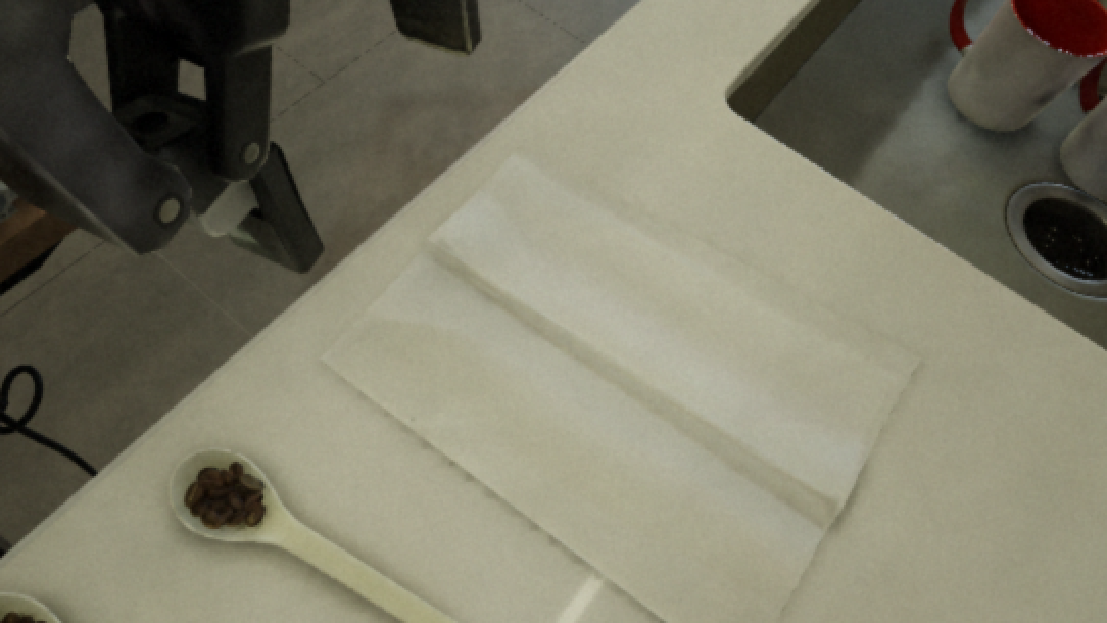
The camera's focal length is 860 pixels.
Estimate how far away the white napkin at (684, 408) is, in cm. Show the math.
Physical size ≈ 23.8 cm
Edges: (441, 226), (833, 520)
Size in the image = sqrt((833 - 441)^2 + (520 - 226)^2) = 490 px
Distance = focal length * physical size / size in the image = 860 * 23.8 / 490 = 41.8 cm
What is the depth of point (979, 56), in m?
0.767
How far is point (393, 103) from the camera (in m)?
1.647
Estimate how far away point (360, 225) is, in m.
1.490
